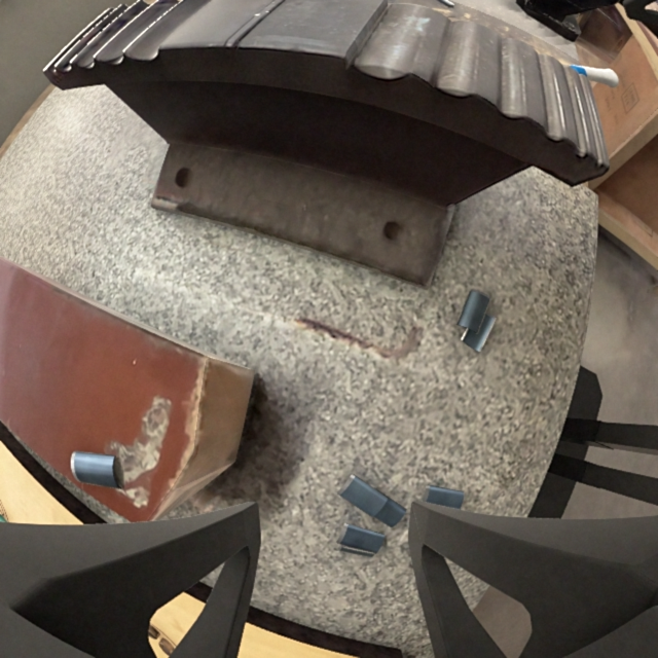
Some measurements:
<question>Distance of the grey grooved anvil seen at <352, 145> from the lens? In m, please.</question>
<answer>0.143 meters.</answer>
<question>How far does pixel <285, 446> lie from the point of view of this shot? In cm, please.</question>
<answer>16.6 centimeters.</answer>
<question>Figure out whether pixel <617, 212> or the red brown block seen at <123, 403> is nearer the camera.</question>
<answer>The red brown block seen at <123, 403>.</answer>
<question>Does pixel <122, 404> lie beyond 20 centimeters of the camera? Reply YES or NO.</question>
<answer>NO.</answer>
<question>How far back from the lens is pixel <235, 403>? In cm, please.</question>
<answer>14.8 centimeters.</answer>
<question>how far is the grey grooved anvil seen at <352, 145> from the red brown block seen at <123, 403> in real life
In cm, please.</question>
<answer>15.1 centimeters.</answer>
